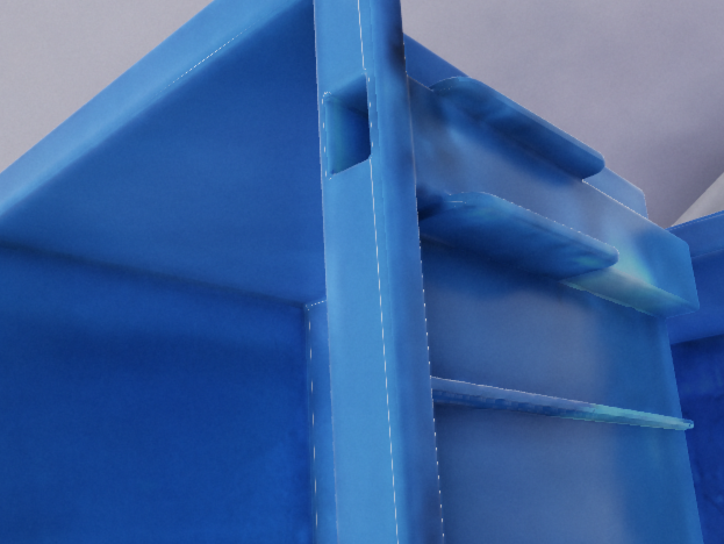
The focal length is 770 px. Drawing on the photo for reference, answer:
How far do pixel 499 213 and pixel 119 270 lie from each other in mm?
147

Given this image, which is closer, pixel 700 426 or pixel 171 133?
pixel 171 133

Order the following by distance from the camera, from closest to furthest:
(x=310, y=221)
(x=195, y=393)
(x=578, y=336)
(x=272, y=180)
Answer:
(x=578, y=336), (x=272, y=180), (x=310, y=221), (x=195, y=393)

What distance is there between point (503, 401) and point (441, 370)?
10 millimetres

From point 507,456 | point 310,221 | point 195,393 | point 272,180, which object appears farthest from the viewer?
point 195,393

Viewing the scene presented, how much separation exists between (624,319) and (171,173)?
0.10 metres

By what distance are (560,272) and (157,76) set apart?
8.0 cm

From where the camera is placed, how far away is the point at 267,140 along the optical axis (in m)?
0.16

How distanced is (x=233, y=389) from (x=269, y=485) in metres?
0.03

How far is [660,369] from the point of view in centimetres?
17.3

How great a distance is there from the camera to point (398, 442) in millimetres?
86

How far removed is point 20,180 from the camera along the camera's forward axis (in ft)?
0.59

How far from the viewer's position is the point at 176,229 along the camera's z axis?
0.20m

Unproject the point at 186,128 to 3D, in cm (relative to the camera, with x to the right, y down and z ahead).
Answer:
(-3.4, -2.8, 15.2)

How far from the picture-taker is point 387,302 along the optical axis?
0.09m

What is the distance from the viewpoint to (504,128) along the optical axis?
0.12 metres

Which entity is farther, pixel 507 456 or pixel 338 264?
pixel 507 456

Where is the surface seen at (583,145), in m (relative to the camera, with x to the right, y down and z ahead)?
(0.038, -0.021, 0.132)

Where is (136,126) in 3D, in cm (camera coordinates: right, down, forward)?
(-4.3, -2.8, 15.0)

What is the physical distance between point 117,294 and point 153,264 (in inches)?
0.52

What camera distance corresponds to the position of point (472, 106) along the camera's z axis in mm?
114

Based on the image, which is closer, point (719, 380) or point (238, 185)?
point (238, 185)

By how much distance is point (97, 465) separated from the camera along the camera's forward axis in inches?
8.08
